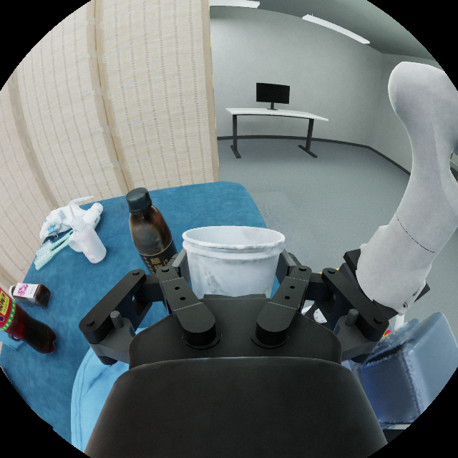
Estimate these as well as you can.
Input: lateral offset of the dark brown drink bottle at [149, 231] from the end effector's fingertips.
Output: left 104 mm
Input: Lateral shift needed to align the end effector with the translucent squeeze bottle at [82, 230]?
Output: left 304 mm
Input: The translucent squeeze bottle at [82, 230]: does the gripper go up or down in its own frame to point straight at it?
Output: down
